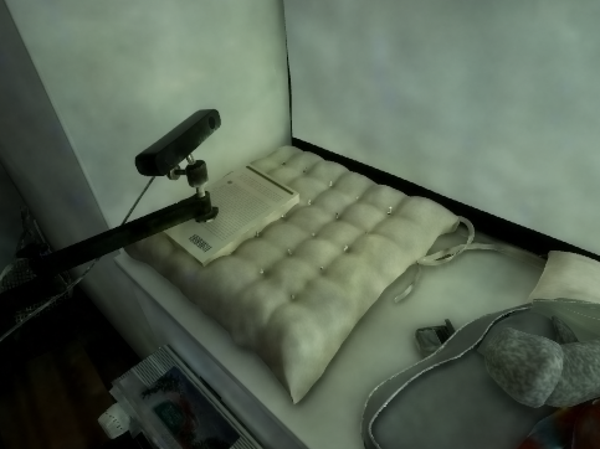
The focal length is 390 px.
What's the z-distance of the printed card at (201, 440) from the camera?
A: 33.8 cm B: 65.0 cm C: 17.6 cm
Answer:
B
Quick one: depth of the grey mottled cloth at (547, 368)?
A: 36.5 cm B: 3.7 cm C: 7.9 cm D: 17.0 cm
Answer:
A
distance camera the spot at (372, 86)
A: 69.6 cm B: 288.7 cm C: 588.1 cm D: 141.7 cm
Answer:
A
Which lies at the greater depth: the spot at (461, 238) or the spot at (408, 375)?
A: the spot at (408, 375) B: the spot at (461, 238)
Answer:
B
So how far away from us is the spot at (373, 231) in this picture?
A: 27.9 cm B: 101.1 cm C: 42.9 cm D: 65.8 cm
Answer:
D
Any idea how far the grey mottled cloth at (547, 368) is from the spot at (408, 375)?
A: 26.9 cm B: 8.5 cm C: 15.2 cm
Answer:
C
